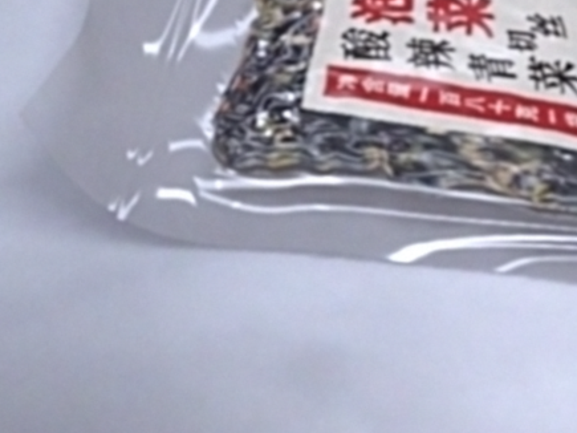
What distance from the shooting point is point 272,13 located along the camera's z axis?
46.2cm

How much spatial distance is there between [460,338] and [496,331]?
0.035 ft

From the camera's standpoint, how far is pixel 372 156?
412 mm

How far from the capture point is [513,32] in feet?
1.516

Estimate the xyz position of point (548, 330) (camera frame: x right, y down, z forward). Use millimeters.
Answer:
(70, 30, 386)

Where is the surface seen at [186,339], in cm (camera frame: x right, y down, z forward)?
(-2.6, 3.1, 37.1)

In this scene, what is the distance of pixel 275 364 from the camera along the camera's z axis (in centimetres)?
36.8

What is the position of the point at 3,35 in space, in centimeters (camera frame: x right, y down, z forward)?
(-8.8, -5.6, 46.1)

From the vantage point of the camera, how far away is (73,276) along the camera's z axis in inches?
15.13

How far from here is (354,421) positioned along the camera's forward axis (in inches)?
14.02

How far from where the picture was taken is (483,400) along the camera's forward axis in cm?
36.5

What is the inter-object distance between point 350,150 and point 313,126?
13mm

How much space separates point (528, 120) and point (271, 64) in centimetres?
7.9

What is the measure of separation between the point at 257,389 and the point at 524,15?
17.6 centimetres

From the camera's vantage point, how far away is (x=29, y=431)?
34.5cm

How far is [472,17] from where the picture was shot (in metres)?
0.466
